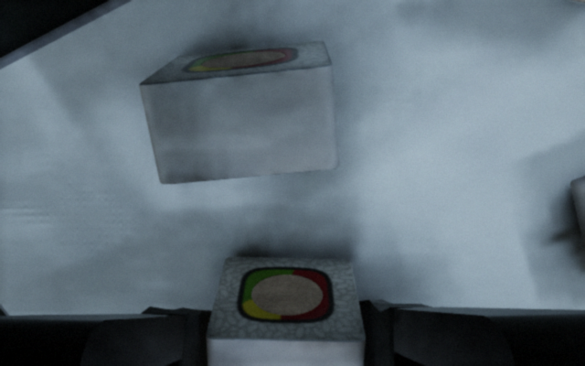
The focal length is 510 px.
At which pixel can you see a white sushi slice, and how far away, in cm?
[268,98], 9.7 cm

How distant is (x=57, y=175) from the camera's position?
5.62 inches

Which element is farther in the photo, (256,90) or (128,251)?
(128,251)

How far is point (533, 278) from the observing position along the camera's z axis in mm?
154

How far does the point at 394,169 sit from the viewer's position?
0.462 feet

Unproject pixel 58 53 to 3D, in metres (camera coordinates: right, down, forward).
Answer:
(-0.059, -0.033, 0.130)

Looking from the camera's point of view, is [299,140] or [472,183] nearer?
[299,140]

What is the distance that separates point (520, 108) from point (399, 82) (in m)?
0.03

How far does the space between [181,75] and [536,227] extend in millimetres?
108

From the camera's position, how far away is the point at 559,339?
6.5 centimetres

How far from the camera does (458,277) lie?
0.505ft

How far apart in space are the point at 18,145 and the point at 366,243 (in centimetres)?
10.1

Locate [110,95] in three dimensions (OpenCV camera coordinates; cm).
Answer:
(-4.8, -2.3, 13.4)

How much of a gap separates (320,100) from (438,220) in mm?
67

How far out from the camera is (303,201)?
145 mm

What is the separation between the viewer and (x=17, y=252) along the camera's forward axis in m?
0.15

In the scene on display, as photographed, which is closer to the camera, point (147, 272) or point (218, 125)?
point (218, 125)

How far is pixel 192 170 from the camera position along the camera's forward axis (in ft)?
0.34
